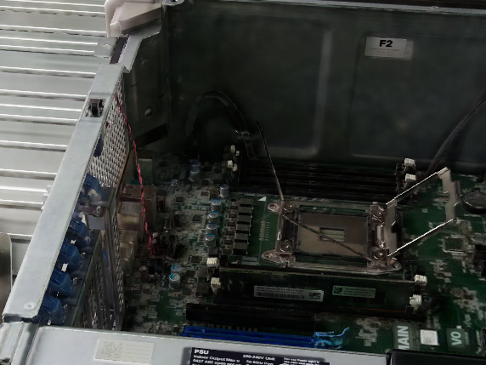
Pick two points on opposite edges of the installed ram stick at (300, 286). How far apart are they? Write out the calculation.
Real span ≈ 13.2 cm
Edge pixels: (219, 280), (411, 296)
Span in pixels = √((411 − 219)² + (296 − 280)²) = 193 px
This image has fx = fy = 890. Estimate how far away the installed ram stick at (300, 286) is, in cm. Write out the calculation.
Depth = focal length × real span ÷ span in pixels = 890 × 13.2 ÷ 193 = 60.9 cm
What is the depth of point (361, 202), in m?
0.71
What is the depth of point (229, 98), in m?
0.72
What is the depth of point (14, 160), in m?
0.78
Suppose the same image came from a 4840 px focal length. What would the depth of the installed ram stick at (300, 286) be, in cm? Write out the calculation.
Depth = focal length × real span ÷ span in pixels = 4840 × 13.2 ÷ 193 = 331.0 cm
